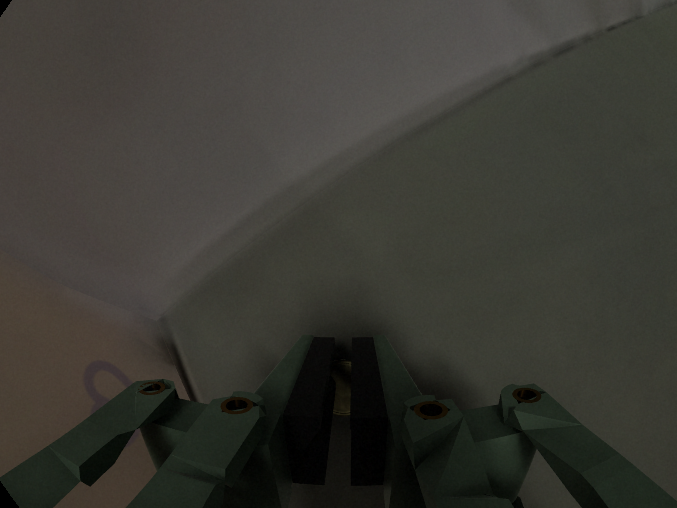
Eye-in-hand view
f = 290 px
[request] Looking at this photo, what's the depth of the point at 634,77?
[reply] 10.1 centimetres
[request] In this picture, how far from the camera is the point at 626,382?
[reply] 7.8 centimetres
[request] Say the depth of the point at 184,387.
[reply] 13.2 centimetres
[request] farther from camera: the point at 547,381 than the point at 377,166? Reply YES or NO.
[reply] NO
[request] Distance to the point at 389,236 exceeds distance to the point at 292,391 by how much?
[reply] 6.1 centimetres
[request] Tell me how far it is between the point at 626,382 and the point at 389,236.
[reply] 13.8 centimetres
